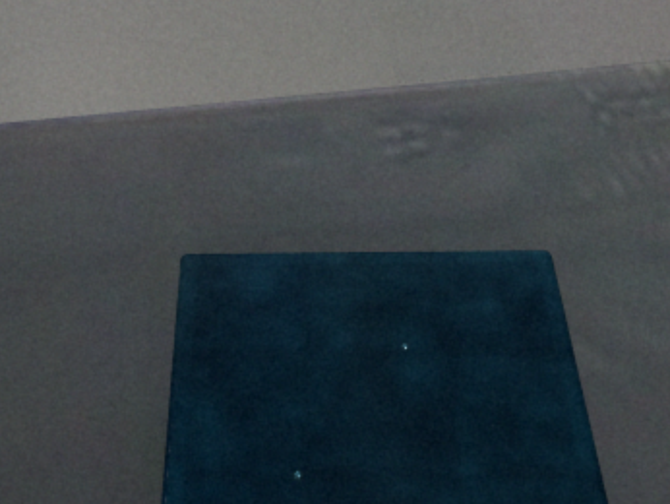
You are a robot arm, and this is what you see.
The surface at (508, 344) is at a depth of 156 mm.
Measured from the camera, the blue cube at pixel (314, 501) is 139 mm away.
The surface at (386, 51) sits 288 mm from the camera.
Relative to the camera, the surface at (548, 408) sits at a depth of 149 mm.
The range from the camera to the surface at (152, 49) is 286 mm.
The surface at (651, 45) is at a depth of 292 mm.
